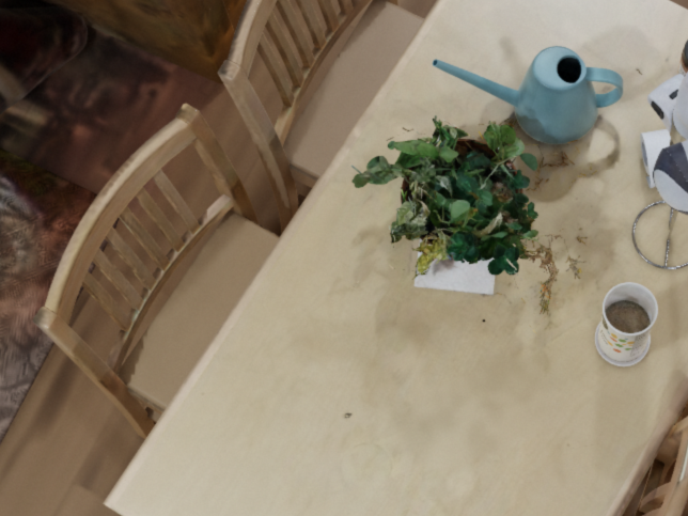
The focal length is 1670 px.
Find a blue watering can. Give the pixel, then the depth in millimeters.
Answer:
[558, 109], 2864 millimeters

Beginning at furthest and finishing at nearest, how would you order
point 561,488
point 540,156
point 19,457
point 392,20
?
1. point 19,457
2. point 392,20
3. point 540,156
4. point 561,488

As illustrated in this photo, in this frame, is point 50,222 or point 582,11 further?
point 50,222

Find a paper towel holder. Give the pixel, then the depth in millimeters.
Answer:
(673, 213), 2819 millimeters

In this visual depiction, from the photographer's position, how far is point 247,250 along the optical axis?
3.27 m

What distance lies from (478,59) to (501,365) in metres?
0.58

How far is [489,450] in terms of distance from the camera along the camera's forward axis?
9.187 ft

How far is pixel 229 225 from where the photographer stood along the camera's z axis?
10.789 feet

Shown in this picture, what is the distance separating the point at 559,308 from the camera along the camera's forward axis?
2.87m

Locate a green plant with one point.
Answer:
[431,203]

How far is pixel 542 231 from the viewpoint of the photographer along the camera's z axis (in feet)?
9.57

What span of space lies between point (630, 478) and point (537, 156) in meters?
0.59

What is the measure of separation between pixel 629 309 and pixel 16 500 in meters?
1.51

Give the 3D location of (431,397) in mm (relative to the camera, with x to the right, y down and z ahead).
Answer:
(148, 238, 2838)

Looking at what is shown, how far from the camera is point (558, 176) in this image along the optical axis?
294.7 cm

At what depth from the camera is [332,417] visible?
2843mm

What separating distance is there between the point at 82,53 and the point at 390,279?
133.7cm

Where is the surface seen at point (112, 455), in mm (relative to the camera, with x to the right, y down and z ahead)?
(-498, 426, 3614)

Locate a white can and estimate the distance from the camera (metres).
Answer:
(622, 333), 2.661 metres

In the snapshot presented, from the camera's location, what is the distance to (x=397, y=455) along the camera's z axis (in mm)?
2811

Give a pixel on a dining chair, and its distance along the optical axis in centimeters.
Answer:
(153, 363), 321.0 centimeters

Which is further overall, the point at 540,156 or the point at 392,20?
the point at 392,20
